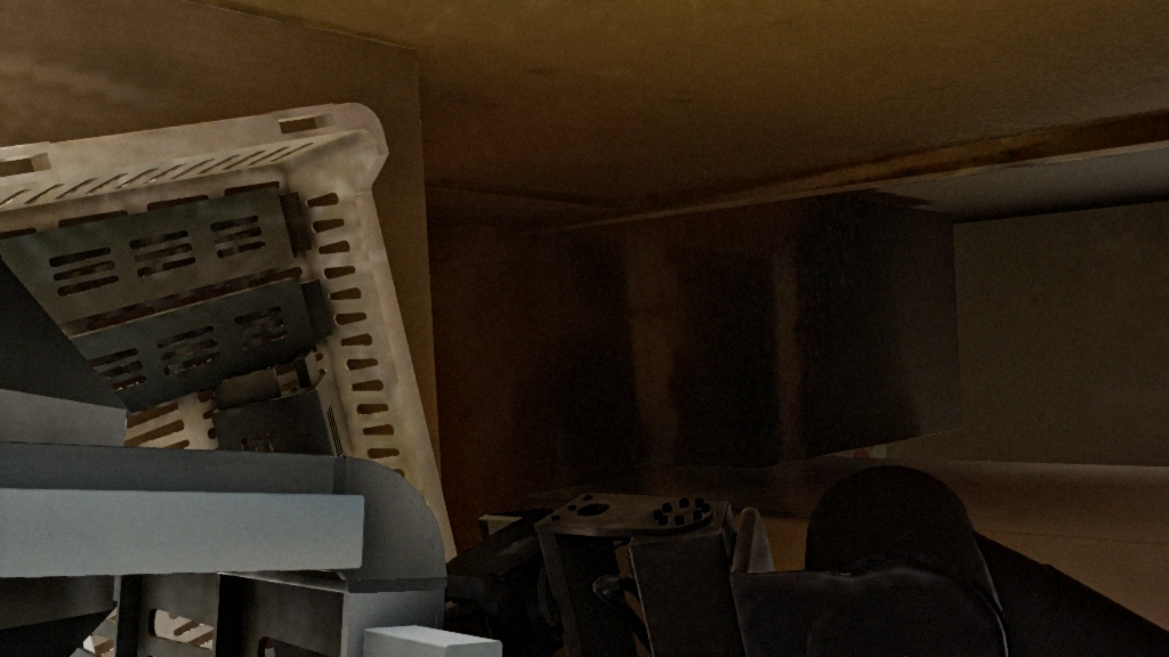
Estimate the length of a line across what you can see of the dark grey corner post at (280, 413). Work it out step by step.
Actual size: about 8.3 cm
Endpoints: (214, 430), (333, 401)
Size in the image = sqrt((333 - 214)^2 + (430 - 401)^2) = 122 px
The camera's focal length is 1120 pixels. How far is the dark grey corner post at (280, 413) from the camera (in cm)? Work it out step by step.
Distance from the camera = focal length * actual size / size in the image = 1120 * 8.3 / 122 = 76.2 cm
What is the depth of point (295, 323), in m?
0.752
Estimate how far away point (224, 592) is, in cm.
19.0
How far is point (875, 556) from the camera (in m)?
0.427
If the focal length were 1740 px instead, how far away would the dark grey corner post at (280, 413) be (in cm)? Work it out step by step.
Distance from the camera = focal length * actual size / size in the image = 1740 * 8.3 / 122 = 118.4 cm
